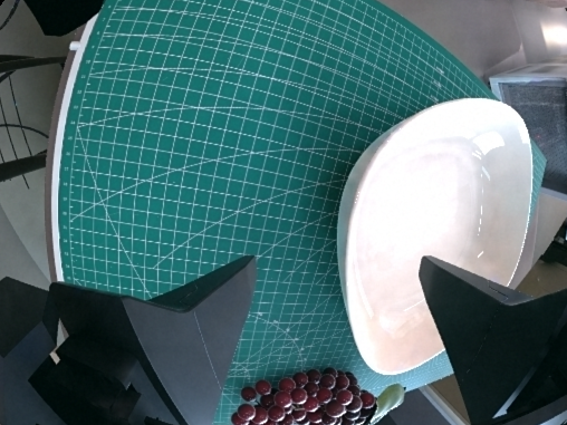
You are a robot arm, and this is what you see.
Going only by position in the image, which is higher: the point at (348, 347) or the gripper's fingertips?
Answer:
the gripper's fingertips
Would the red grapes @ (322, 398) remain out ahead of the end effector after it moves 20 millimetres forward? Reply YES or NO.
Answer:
YES
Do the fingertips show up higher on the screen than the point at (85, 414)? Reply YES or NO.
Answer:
YES
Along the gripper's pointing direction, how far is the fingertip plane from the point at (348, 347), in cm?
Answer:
10.0 centimetres
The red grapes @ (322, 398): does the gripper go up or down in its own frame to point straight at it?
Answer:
down
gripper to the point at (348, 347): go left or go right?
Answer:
right
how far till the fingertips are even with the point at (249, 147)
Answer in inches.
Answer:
2.6 inches
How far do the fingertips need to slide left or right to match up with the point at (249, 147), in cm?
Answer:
5.3 centimetres to the left
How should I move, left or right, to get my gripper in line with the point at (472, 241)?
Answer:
right
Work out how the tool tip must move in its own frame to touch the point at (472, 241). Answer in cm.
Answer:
17.4 centimetres to the right, then 5.4 centimetres down, then 15.4 centimetres forward
